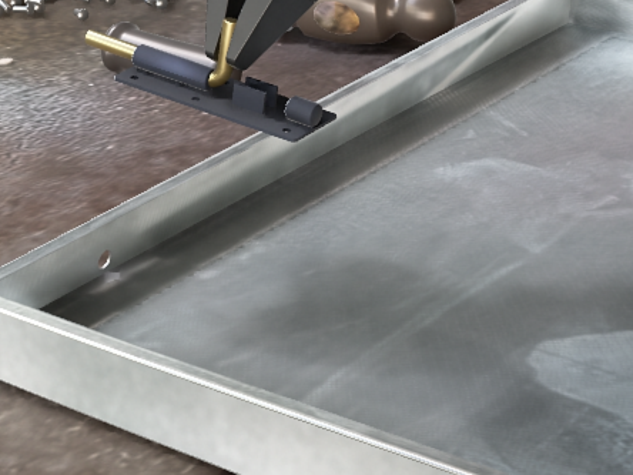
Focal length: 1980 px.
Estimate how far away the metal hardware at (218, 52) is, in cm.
67.4
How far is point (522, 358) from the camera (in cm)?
65.8
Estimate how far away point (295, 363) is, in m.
0.665
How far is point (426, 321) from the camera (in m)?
0.686
